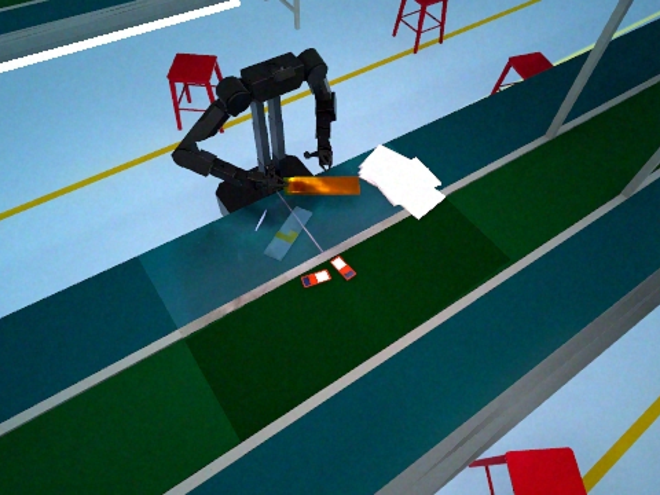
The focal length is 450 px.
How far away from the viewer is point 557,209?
2.235 meters

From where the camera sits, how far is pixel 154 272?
1978 millimetres

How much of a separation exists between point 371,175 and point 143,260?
3.823 feet

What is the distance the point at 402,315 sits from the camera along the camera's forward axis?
1893 millimetres

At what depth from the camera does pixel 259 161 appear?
8.370 ft

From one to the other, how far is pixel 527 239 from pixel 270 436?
1.460m

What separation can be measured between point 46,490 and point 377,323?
1.283 metres

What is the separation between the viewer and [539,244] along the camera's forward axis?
211.4 cm

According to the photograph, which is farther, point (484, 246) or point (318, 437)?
point (484, 246)

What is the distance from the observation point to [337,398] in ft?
5.556

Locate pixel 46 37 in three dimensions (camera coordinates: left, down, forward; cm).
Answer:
(62.6, -46.3, 101.6)

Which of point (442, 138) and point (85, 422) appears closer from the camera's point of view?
point (85, 422)

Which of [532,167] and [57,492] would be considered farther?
[532,167]

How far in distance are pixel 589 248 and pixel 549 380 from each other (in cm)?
178.2

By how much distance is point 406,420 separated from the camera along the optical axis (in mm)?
1653

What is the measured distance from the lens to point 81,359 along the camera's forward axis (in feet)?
5.776

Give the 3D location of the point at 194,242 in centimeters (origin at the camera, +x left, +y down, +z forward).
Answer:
(61.5, -2.2, 207.0)

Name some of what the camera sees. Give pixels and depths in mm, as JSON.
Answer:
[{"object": "stool", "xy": [184, 70], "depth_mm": 3226}]
